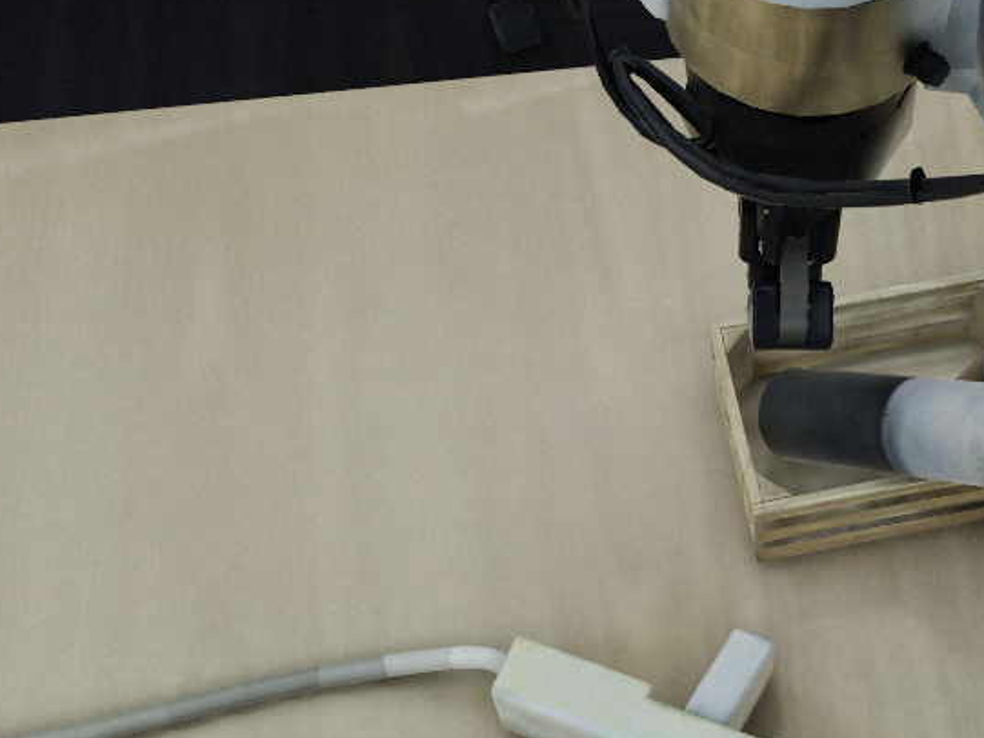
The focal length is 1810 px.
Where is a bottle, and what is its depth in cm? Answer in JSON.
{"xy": [883, 422], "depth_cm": 84.7}
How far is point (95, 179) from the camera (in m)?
1.036
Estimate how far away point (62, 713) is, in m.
0.879
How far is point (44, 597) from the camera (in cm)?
91.0
